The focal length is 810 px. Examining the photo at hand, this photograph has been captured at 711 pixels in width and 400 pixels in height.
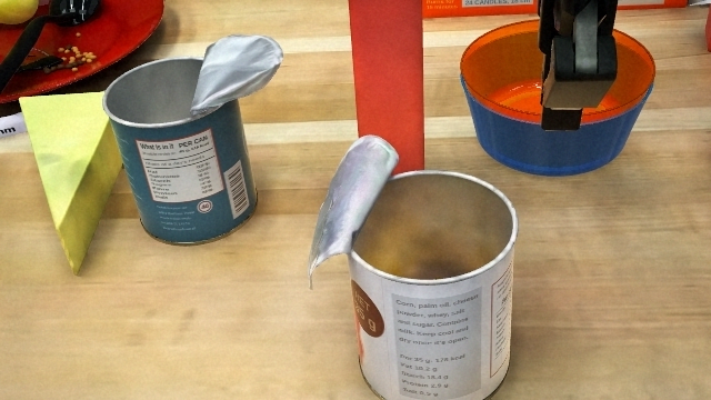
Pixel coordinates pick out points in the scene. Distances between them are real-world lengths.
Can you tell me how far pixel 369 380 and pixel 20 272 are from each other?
0.228 meters

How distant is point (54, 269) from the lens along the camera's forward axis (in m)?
0.478

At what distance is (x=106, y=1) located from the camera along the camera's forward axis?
754 millimetres

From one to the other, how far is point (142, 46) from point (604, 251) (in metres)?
0.437

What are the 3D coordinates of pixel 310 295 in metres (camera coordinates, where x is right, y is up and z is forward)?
(-0.025, -0.052, 0.444)

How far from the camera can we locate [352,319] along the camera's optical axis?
428 mm

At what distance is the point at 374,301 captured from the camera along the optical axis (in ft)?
1.125

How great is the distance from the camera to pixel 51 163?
499 millimetres

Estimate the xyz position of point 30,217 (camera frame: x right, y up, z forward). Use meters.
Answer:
(-0.209, -0.011, 0.519)

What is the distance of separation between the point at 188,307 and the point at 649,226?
0.266 metres

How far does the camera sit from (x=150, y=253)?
482 mm

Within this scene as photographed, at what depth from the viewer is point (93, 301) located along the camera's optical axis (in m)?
0.454

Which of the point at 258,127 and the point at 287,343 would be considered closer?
the point at 287,343

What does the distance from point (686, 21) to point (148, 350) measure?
1.628ft

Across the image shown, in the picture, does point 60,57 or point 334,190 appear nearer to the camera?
point 334,190

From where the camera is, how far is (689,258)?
1.455ft

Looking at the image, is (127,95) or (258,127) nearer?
(127,95)
